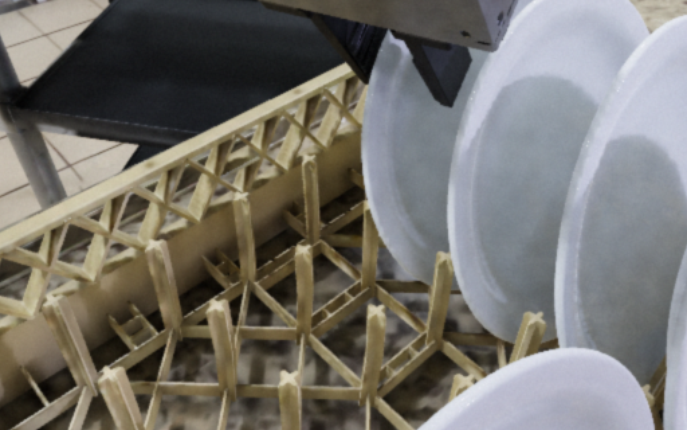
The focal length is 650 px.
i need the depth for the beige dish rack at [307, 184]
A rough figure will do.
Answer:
41cm.
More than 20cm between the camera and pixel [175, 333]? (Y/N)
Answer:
Y.
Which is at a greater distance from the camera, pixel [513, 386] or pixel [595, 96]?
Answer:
Pixel [595, 96].
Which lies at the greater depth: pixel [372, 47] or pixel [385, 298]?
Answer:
Pixel [385, 298].
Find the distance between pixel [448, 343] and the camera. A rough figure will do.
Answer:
39cm.
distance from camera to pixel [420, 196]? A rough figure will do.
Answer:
38cm.
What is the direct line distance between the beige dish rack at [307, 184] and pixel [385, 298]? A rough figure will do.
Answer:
9cm.
